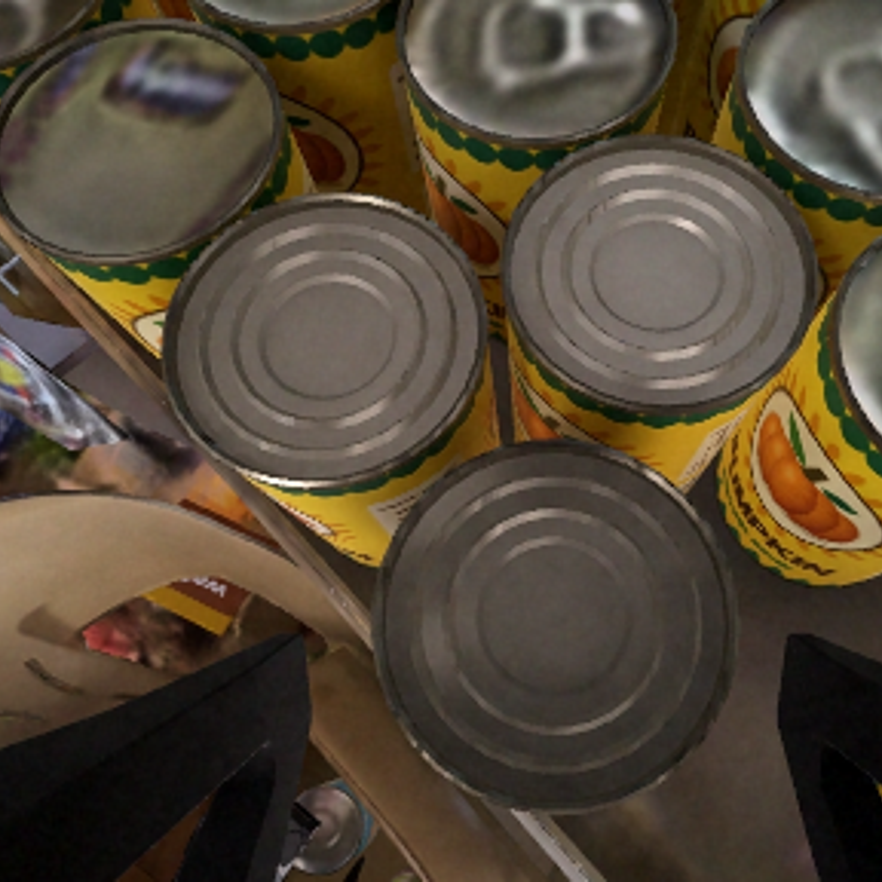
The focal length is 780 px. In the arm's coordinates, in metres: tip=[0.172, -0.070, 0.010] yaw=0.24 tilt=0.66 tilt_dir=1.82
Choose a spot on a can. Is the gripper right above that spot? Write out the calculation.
Can: at (519, 629)
Spot straight below the gripper: (543, 677)
Offset right in the image ≈ -0.004 m
Offset up in the image ≈ 0.007 m
Image right, in the arm's axes = (cos(yaw), sin(yaw)) = (cos(0.24), sin(0.24)) = (0.971, 0.238)
Image up, in the arm's axes = (-sin(yaw), cos(yaw)) = (-0.238, 0.971)
Move = offset right × image right + offset up × image up = -0.004 × (0.971, 0.238) + 0.007 × (-0.238, 0.971) = (-0.006, 0.006) m
Goal = tip + move = (0.172, -0.070) + (-0.006, 0.006) = (0.166, -0.064) m
Length of the move = √((-0.006)² + 0.006²) = 0.008 m
Lined up (within 0.02 m)? 0.008 < 0.02, so yes
